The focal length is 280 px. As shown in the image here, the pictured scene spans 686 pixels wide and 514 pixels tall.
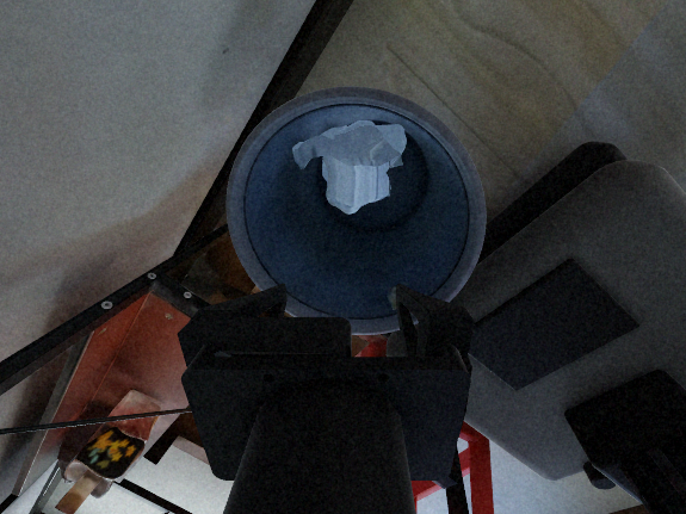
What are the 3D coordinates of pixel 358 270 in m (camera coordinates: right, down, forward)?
(0.026, 0.020, 0.458)

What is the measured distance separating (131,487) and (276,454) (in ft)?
3.140

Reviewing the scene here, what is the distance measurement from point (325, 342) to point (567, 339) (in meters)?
0.445

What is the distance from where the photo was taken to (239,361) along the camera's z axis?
10.2 centimetres

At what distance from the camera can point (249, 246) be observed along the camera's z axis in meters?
0.334

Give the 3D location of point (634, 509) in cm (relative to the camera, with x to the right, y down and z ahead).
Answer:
(89.3, 77.1, 84.0)

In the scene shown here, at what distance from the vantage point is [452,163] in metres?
0.258

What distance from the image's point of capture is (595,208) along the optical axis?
1.066 feet

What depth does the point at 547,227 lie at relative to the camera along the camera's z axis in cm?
36.1

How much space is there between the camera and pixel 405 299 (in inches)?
6.66

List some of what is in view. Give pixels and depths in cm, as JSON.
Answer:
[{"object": "pale blue plastic bag", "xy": [351, 168], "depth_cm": 45.7}]

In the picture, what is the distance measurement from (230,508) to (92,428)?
0.681 meters

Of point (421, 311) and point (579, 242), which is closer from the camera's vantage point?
point (421, 311)

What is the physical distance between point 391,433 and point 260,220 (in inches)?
12.05

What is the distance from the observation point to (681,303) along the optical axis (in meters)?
0.346

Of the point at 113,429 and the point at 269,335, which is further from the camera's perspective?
the point at 113,429

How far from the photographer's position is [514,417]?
49.0 centimetres

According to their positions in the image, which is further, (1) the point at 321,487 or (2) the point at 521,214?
(2) the point at 521,214
